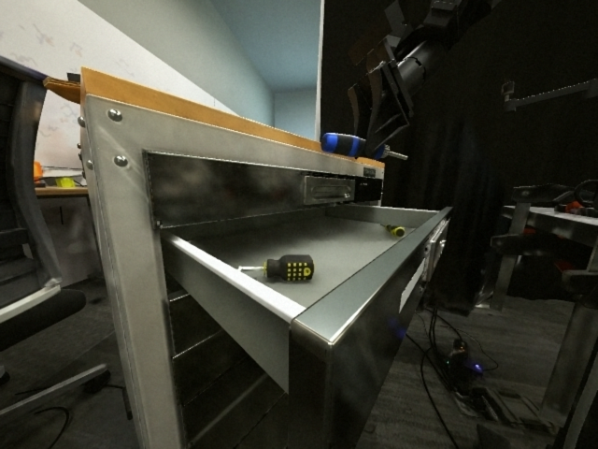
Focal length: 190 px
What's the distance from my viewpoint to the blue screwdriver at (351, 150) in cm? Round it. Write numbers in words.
thirty-one centimetres
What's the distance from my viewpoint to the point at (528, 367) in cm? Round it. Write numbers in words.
eighty-seven centimetres
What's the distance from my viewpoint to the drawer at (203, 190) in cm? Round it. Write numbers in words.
twenty-one centimetres
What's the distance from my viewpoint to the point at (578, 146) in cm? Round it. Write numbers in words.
one hundred eleven centimetres
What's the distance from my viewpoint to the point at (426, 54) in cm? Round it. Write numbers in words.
thirty-one centimetres
